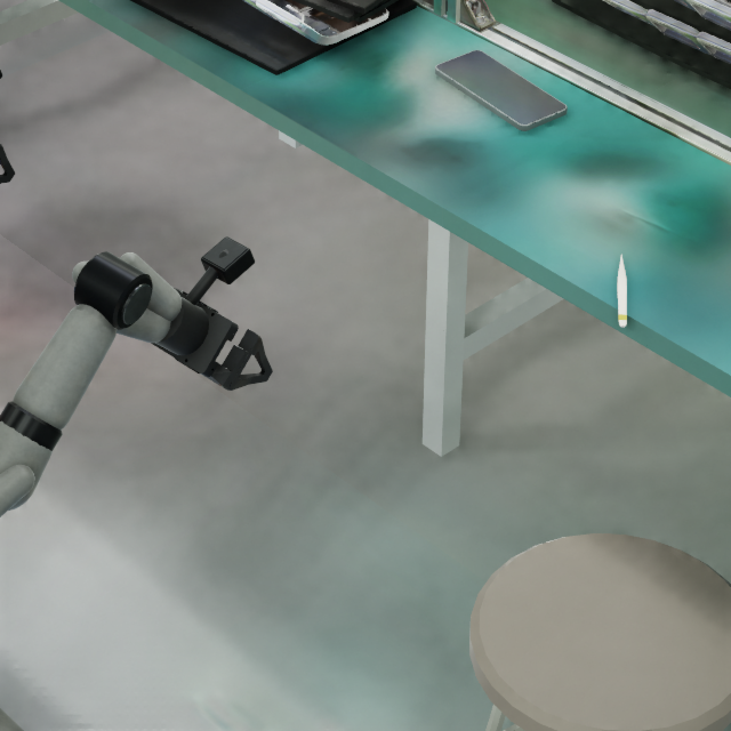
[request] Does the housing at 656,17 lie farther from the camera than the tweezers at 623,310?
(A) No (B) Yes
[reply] B
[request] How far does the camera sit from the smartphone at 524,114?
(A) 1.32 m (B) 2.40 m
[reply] B
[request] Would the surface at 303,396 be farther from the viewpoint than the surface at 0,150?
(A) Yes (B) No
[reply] A
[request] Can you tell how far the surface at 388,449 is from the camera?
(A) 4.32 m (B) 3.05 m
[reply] B
